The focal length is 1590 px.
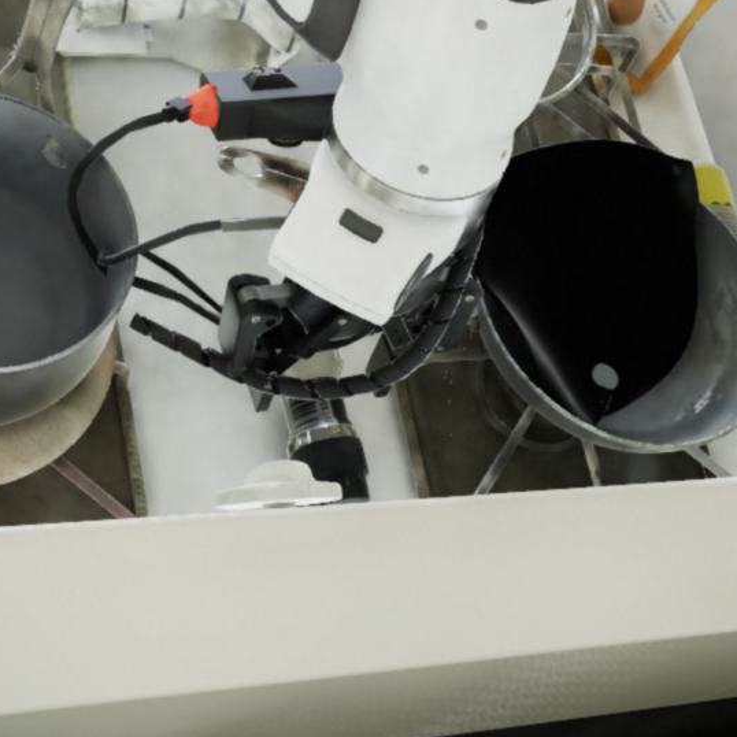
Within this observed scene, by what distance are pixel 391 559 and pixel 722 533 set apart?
0.157 meters

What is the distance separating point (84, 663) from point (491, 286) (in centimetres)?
44.0

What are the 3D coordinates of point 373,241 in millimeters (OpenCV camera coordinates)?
(2, -58, 733)

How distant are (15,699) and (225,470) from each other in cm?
36.5

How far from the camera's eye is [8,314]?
0.861 m

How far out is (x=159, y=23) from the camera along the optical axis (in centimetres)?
104.3

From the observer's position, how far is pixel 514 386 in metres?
0.945

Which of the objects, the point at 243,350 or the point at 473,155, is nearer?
the point at 473,155

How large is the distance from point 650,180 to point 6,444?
446 mm

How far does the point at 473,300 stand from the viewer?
87.5 centimetres

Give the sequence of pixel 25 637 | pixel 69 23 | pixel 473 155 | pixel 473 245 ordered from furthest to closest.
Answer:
pixel 69 23 > pixel 473 245 > pixel 473 155 > pixel 25 637

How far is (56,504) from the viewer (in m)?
0.887

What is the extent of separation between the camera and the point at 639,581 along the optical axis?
672mm

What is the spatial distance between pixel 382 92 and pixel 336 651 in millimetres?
246

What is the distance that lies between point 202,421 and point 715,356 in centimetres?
33.8

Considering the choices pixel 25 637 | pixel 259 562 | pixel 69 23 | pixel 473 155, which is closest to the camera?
pixel 25 637

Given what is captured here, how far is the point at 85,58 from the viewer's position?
1.023m

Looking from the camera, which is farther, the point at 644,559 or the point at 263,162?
the point at 263,162

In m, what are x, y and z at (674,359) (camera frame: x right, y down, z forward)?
(0.195, -0.006, 1.016)

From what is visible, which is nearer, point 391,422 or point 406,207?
point 406,207

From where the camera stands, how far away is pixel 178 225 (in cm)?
98.7

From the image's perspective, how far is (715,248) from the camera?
1.041 m

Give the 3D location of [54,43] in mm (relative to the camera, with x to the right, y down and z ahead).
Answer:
(-167, -173, 840)
